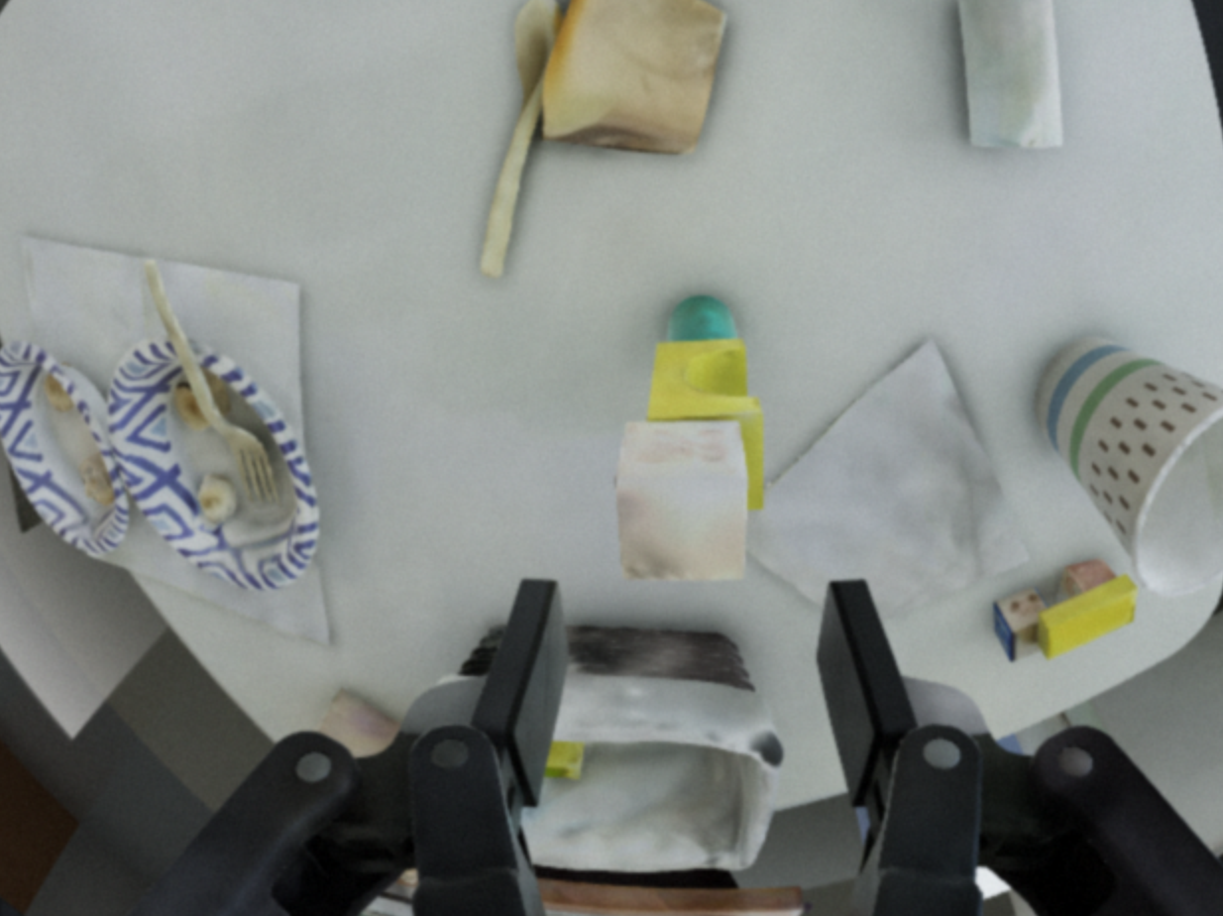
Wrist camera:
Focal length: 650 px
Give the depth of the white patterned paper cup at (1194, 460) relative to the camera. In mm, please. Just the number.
237
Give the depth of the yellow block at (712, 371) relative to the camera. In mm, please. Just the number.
207
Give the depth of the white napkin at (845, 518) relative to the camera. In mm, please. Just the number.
313
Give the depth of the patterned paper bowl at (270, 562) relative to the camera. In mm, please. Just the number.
291
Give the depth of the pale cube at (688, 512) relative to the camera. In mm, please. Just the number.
138
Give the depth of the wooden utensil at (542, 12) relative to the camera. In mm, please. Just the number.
229
